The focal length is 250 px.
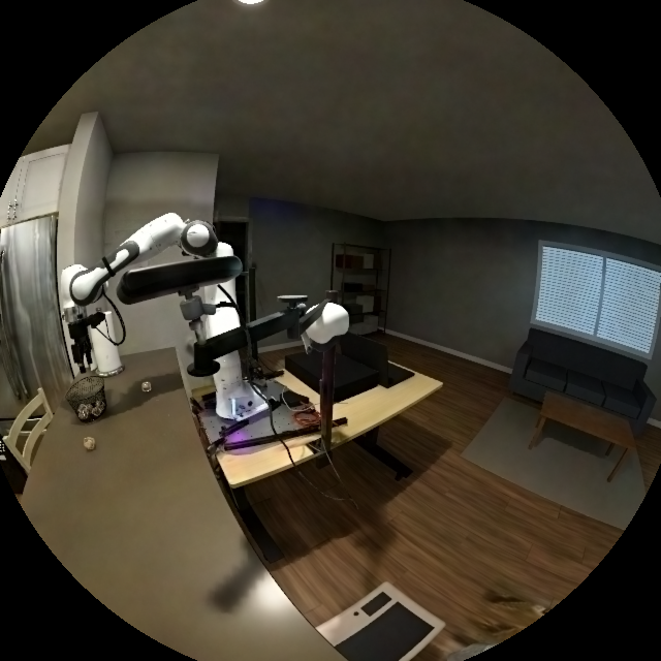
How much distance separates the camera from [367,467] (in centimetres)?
162.4

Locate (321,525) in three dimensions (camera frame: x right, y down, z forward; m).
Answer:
(-0.052, 1.146, 1.127)

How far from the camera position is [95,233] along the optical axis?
104.6 centimetres

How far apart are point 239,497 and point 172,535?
34.66 inches

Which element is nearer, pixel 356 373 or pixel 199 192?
pixel 356 373

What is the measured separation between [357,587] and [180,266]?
4.768 feet

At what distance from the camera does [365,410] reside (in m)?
1.036

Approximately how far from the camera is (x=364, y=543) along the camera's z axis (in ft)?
3.268

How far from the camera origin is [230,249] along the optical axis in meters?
0.737

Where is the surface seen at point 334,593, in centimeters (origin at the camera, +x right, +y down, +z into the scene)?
(1.7, 126.7, 69.1)

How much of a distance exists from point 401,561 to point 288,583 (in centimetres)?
59.8

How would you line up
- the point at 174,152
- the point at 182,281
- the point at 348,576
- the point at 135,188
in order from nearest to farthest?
the point at 182,281
the point at 348,576
the point at 135,188
the point at 174,152

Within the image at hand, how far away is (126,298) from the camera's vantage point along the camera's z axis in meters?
0.184

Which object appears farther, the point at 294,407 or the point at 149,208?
the point at 149,208

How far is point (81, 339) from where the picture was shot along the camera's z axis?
0.503 m

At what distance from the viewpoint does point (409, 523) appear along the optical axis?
111.3 cm

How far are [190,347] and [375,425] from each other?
173.1 centimetres

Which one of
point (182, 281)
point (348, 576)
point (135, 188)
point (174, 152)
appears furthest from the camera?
point (174, 152)

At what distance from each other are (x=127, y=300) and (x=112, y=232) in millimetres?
1986

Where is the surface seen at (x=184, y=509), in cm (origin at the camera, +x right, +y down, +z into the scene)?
(-32.1, 39.4, 36.9)

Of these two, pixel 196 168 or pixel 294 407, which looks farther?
pixel 196 168

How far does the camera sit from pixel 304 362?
1.320 metres

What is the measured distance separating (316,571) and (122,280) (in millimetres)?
1437
